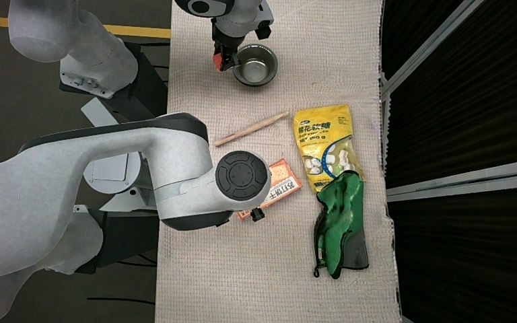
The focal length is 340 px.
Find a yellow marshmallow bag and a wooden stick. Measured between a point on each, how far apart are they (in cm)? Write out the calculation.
Yellow marshmallow bag: at (331, 138), depth ≈ 95.0 cm
Wooden stick: at (247, 130), depth ≈ 98.7 cm
Difference in the image plane ≈ 23.8 cm
Depth difference = 98.7 - 95.0 = 3.7 cm
Distance = √(difference in the image plane² + depth difference²) = √(23.8² + 3.7²) = 24.1 cm
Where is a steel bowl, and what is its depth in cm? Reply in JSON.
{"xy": [250, 57], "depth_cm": 102.1}
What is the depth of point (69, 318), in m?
1.591
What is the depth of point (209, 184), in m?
0.457
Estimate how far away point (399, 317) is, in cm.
92.8
